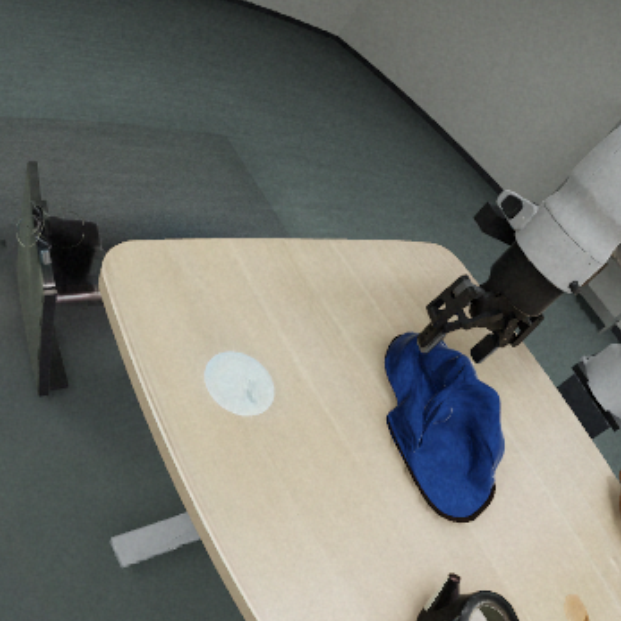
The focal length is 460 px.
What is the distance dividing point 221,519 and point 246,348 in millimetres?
187

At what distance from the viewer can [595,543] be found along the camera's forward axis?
21.00 inches

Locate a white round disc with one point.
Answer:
[228,378]

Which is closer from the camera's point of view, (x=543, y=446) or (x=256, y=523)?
(x=256, y=523)

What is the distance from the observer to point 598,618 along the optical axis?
0.435 meters

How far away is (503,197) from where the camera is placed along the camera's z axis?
462 millimetres

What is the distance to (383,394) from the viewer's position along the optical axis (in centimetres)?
53.3

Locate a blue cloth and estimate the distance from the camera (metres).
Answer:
[464, 414], 0.492 metres

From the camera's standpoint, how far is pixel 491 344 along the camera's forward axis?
1.743 feet

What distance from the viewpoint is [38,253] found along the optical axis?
2.719ft

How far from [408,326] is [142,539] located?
0.759 m

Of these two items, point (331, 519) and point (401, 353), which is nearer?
point (331, 519)

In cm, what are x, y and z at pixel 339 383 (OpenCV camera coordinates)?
(3.1, 8.1, 51.0)

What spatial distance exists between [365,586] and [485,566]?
0.163m

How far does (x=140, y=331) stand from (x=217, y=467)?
14.9 cm

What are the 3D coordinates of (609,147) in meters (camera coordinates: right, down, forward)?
(0.265, -0.151, 0.339)

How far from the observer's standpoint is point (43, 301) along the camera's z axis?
31.56 inches

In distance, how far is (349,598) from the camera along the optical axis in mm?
341

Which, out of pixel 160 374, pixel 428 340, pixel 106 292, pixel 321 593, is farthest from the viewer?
pixel 428 340
